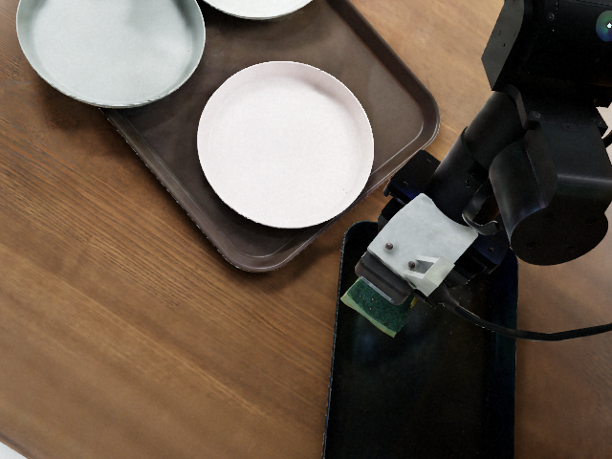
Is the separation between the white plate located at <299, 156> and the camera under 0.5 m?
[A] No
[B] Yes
[A] No
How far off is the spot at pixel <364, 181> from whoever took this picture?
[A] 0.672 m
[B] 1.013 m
[A] 0.672 m
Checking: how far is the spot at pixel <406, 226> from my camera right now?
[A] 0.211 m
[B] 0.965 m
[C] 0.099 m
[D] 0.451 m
[D] 0.451 m
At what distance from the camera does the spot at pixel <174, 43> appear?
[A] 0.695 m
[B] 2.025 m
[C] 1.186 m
[A] 0.695 m
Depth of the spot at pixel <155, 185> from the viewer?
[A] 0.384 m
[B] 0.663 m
[B] 0.663 m
